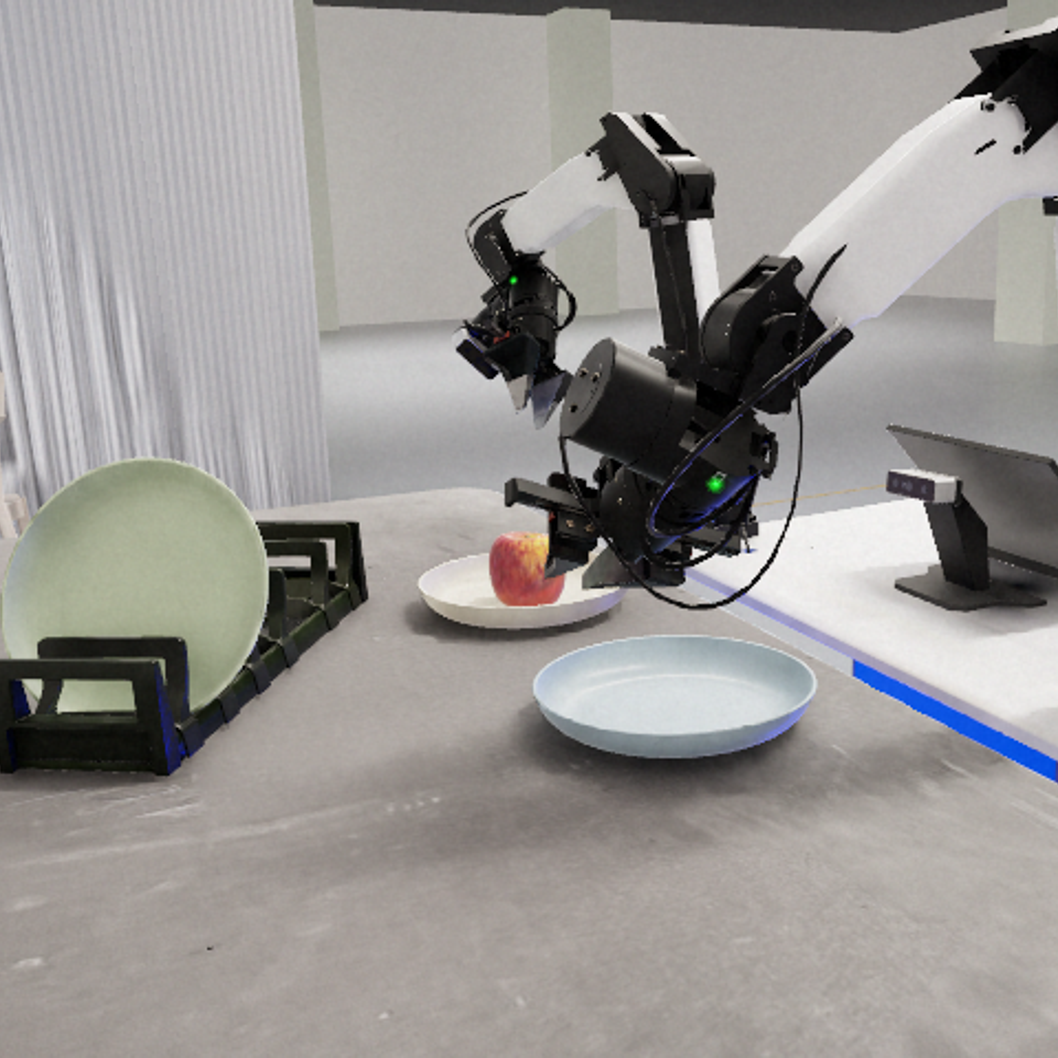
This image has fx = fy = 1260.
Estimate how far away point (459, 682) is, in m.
0.971
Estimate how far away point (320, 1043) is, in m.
0.542
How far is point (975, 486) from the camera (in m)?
1.165
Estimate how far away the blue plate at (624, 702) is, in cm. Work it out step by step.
Physical span ≈ 19.5 cm
Edge pixels: (533, 696), (813, 696)
Apparent span = 813 - 533 = 280 px
Distance = focal length * physical span / apparent span = 1260 * 19.5 / 280 = 87.8 cm
